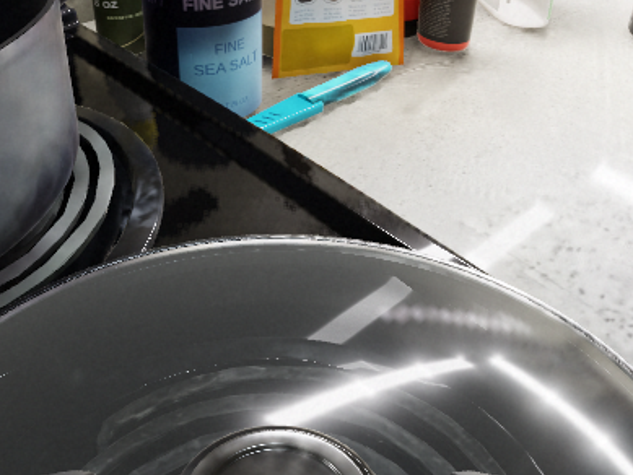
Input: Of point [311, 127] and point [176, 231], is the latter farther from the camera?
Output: no
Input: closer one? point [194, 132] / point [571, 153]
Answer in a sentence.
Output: For point [194, 132] versus point [571, 153], closer to the camera is point [194, 132].
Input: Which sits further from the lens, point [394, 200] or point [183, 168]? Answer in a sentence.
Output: Comparing how far point [183, 168] and point [394, 200] are from the camera, the farther is point [394, 200].
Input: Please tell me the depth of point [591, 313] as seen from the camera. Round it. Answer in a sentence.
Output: Relative to the camera, point [591, 313] sits at a depth of 31 centimetres.
